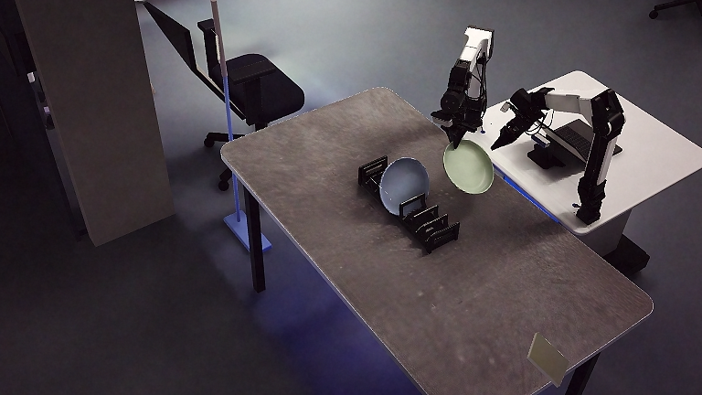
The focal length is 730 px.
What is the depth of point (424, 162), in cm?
262.7
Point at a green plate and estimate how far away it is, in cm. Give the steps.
Pixel: (466, 165)
Edge pixels: (447, 145), (488, 187)
Size in the image = sqrt((488 - 447)^2 + (187 - 145)^2) = 59 px
Actual size ≈ 19.6 cm
Depth = focal length * actual size / size in the image = 730 * 19.6 / 59 = 242.5 cm
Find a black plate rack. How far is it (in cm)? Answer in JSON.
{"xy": [429, 239], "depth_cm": 226.1}
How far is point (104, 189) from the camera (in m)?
3.135
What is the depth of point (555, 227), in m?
2.403
